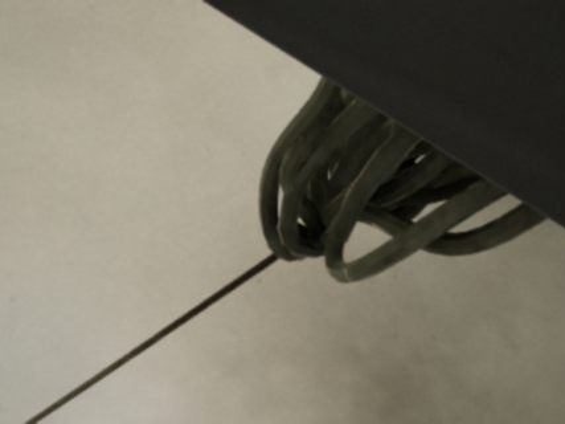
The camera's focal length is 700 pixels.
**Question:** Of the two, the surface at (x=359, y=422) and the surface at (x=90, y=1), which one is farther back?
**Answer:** The surface at (x=90, y=1)

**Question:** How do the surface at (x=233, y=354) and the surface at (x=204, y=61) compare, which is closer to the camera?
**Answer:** The surface at (x=233, y=354)

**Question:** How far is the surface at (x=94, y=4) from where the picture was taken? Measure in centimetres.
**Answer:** About 109.7 cm

